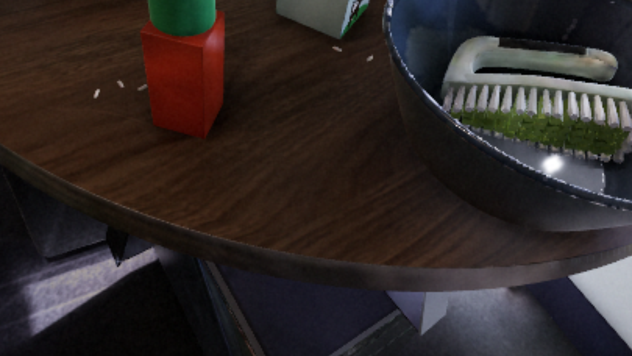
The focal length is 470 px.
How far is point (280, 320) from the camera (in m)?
0.599
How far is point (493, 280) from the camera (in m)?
0.225
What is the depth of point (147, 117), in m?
0.250
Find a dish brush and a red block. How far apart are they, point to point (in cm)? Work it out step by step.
Dish brush: pixel (584, 103), depth ~ 24.0 cm
Red block: pixel (177, 78), depth ~ 21.7 cm
Offset across the image ~ 20.3 cm
Depth offset = 24.0 - 21.7 = 2.3 cm
Distance = sqrt(offset across the image**2 + depth offset**2) = sqrt(20.3**2 + 2.3**2) = 20.4 cm
